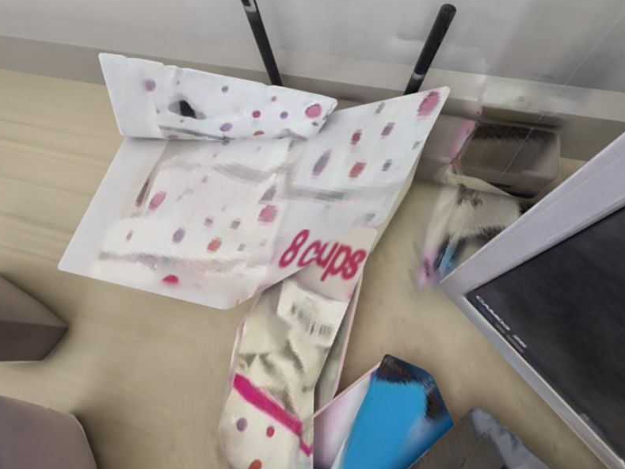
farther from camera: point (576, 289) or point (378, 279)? Point (378, 279).
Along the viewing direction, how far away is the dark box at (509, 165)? 306mm.
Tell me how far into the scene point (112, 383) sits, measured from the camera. 332mm.
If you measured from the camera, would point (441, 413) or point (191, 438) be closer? Point (441, 413).
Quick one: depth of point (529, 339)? 215mm.
